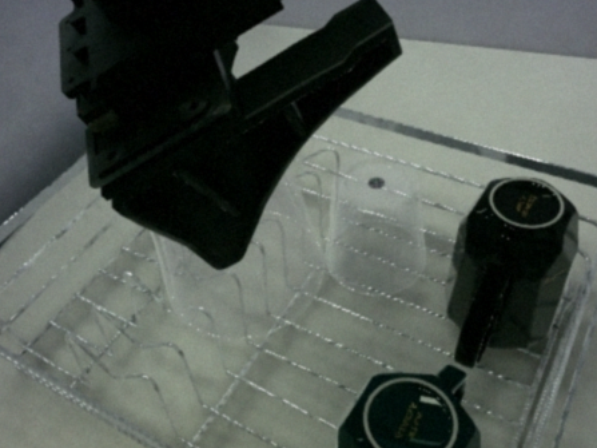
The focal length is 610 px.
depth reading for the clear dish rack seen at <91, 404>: 0.351 m
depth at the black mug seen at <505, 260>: 0.391 m
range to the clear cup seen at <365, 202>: 0.441 m
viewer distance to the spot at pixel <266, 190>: 0.221 m
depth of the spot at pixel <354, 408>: 0.314 m
